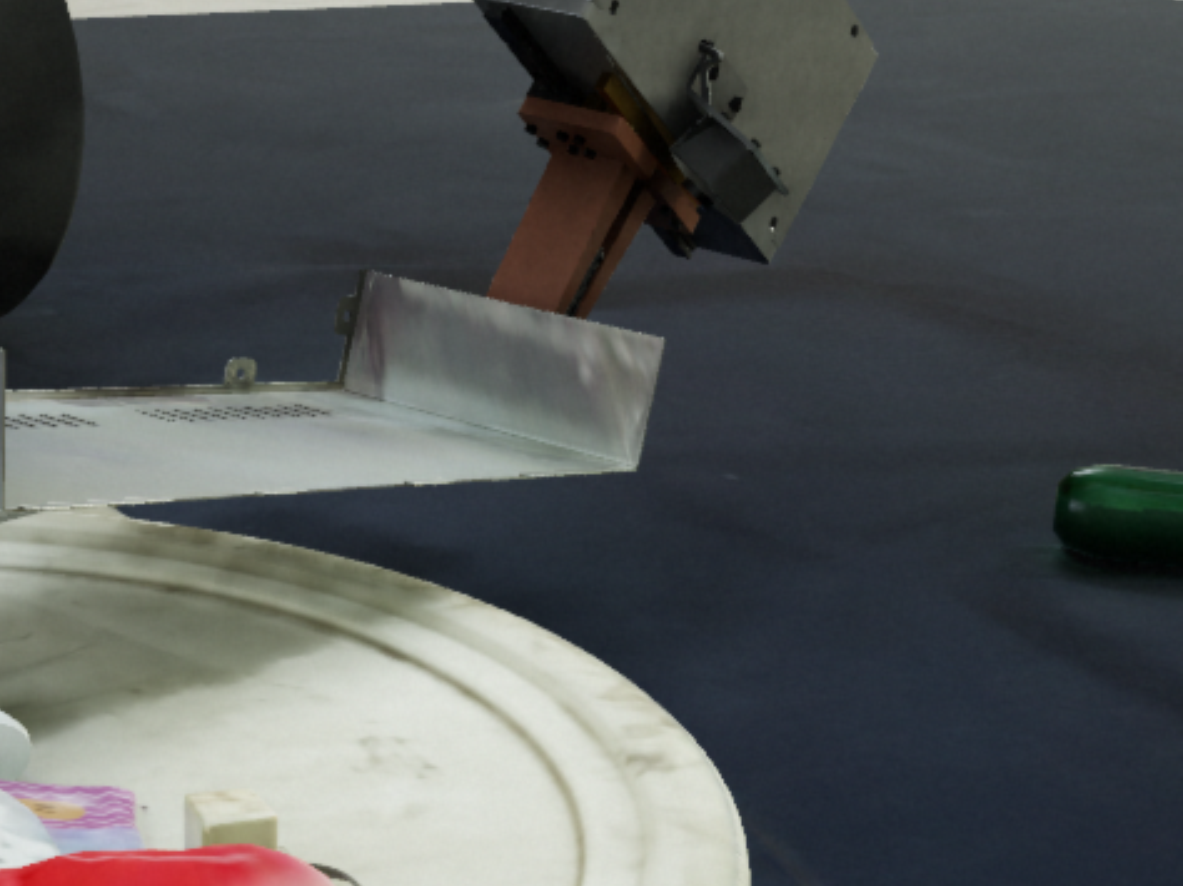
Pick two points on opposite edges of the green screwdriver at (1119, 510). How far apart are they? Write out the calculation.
Actual span: about 3.0 cm
Edges: (1115, 561), (1124, 467)
Apparent span = sqrt((1124 - 1115)^2 + (561 - 467)^2) = 94 px
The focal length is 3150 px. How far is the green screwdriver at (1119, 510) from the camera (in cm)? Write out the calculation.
Depth = focal length * actual span / apparent span = 3150 * 3.0 / 94 = 100.5 cm
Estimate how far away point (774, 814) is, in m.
0.833
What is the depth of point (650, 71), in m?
0.940
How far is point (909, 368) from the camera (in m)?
1.245
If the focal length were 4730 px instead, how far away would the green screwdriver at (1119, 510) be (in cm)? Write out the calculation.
Depth = focal length * actual span / apparent span = 4730 * 3.0 / 94 = 151.0 cm
